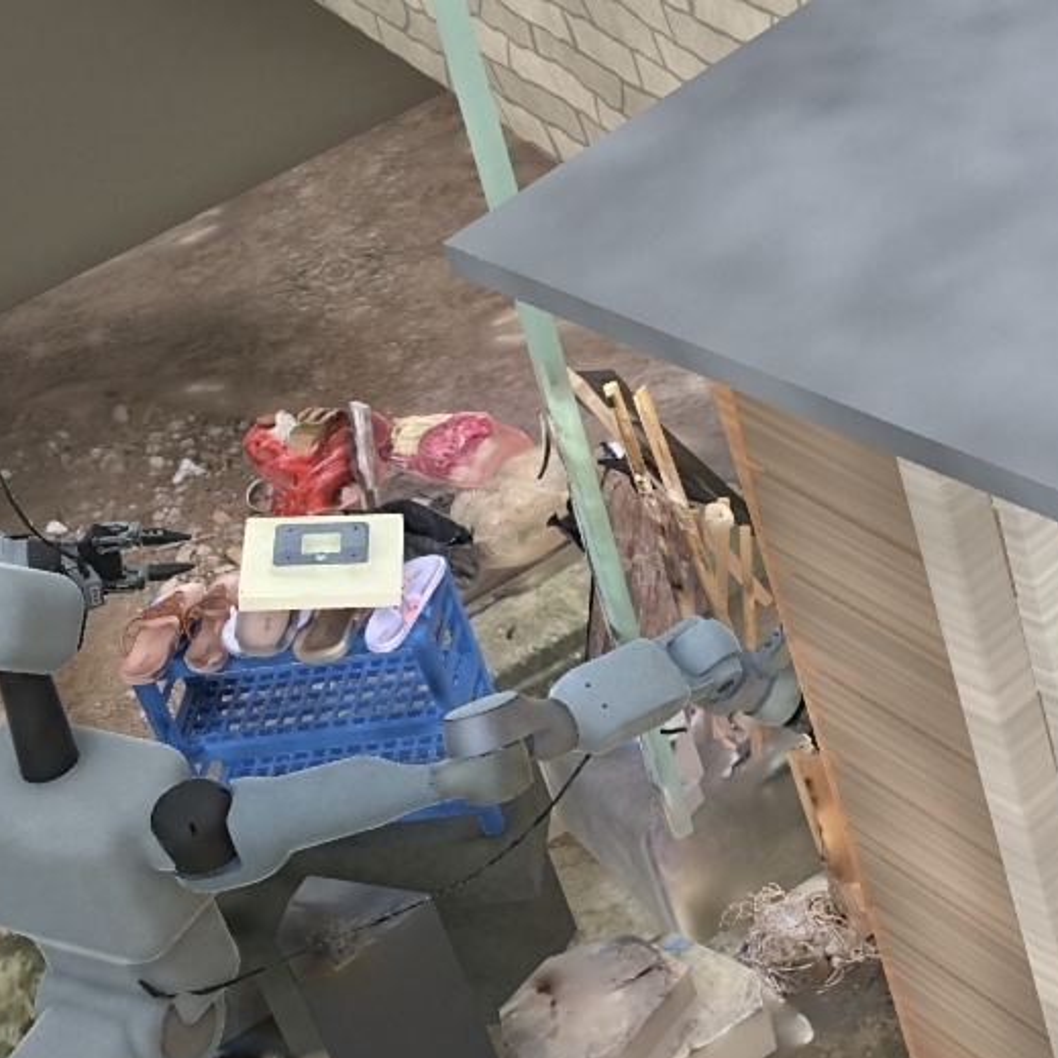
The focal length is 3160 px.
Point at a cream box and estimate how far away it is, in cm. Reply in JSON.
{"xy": [319, 569], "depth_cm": 396.4}
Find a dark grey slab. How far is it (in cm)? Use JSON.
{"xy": [427, 1026], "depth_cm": 422.3}
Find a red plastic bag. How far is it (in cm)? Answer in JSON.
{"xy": [290, 457], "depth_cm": 463.7}
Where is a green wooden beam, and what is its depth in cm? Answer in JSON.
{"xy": [577, 461], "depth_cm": 401.8}
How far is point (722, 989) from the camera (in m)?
4.276
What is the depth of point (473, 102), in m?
3.756
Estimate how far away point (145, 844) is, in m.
3.712
